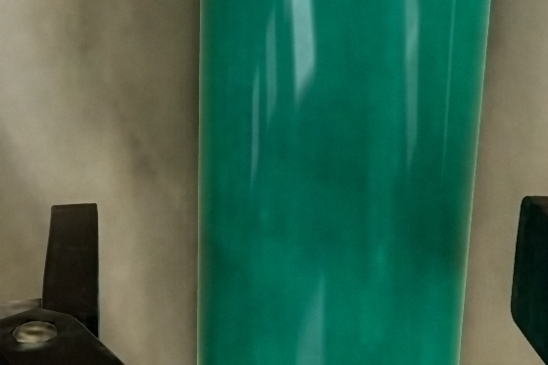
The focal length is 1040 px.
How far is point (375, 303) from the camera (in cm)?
17.0
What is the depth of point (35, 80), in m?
0.19
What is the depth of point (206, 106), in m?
0.17
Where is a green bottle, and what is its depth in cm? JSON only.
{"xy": [354, 156], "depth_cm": 16.1}
